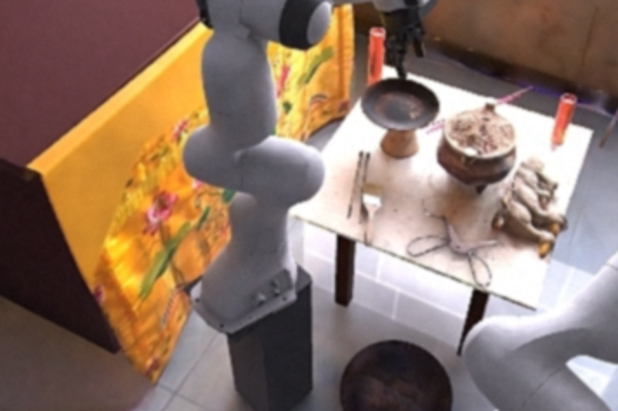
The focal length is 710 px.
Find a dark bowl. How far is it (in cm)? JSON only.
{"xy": [419, 389], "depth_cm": 184.6}
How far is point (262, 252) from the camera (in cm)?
134.6
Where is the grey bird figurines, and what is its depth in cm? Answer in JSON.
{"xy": [537, 212], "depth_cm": 161.0}
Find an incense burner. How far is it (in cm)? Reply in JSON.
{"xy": [485, 150], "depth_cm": 156.7}
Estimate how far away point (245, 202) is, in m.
1.311
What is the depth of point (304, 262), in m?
2.115
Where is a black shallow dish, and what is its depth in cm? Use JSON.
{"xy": [384, 103], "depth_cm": 172.1}
